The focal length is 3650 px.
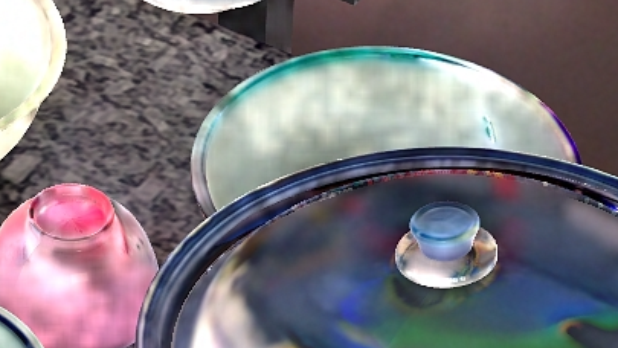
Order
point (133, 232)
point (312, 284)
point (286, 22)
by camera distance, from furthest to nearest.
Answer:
point (286, 22)
point (133, 232)
point (312, 284)

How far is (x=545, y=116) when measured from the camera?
2464mm

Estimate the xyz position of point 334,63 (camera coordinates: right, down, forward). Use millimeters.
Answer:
(18, -76, 2506)

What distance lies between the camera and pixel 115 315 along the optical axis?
93.65 inches

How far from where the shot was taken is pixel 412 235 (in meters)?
2.092

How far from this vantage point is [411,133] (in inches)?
99.61

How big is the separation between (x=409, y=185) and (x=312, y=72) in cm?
35.5

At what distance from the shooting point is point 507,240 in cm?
210.3

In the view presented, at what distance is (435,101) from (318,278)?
457 mm

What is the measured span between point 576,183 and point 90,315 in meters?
0.346

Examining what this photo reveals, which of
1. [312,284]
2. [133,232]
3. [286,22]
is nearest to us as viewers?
[312,284]

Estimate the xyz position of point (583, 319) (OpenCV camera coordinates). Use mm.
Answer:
(155, 82, 2053)

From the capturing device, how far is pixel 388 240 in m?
2.105

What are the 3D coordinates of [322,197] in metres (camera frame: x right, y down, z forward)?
(0.008, 0.014, 2.174)

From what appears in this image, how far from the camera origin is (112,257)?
7.783 ft

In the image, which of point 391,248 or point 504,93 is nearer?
point 391,248

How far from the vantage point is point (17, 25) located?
2.564m

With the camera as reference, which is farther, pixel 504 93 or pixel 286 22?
pixel 286 22

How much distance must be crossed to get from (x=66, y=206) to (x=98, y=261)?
0.163 feet

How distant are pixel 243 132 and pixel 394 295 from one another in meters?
0.440

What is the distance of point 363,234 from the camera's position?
2.113 m

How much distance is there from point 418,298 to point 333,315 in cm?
4.9
